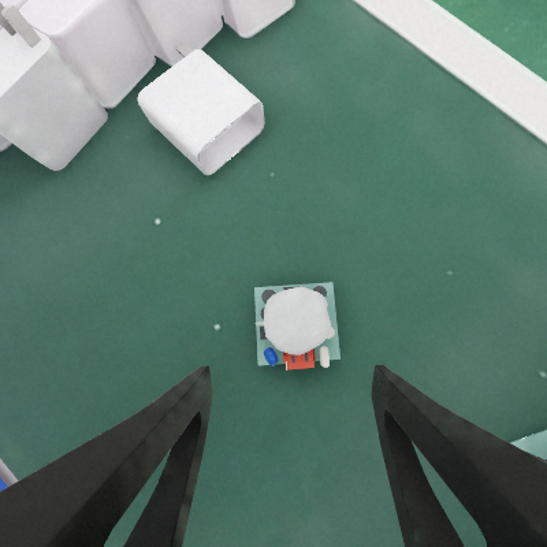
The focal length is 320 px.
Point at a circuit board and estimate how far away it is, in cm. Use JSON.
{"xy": [297, 319], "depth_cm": 15.8}
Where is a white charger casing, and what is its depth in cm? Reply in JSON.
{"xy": [38, 85], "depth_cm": 15.9}
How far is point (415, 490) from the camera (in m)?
0.086
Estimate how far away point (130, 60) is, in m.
0.198
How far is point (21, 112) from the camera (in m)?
0.159
